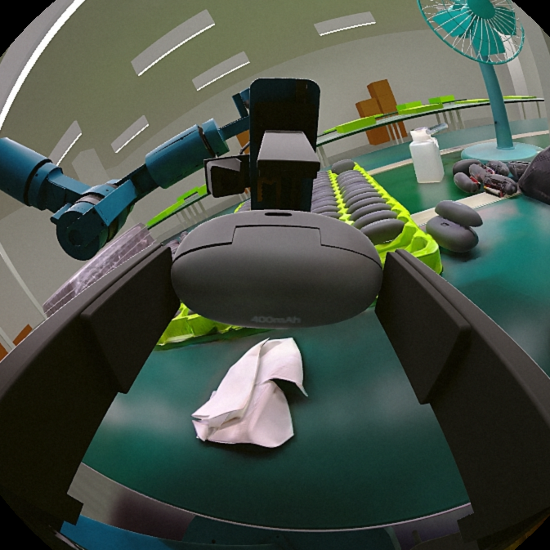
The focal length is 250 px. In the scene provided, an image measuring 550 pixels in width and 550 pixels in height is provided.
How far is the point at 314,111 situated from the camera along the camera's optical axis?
12.7cm

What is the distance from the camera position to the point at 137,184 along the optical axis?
13.40 inches

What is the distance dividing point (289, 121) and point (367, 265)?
0.114m

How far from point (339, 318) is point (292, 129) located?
123 mm

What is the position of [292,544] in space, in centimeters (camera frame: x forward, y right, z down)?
(30.8, 3.0, 59.8)

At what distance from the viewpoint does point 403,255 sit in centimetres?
6.6

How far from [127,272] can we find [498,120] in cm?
66.3

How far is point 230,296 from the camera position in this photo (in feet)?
0.205

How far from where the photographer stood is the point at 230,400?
17.4 centimetres

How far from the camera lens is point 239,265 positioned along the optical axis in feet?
0.208

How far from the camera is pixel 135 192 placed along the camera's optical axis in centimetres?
33.3

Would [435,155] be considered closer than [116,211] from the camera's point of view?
No

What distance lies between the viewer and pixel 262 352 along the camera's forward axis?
21.6 cm

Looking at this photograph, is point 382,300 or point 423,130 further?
point 423,130

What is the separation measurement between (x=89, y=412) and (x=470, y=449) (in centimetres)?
7.4

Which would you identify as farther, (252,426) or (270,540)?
(270,540)

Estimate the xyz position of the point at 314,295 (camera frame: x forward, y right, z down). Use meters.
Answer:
(0.062, 0.010, 0.005)
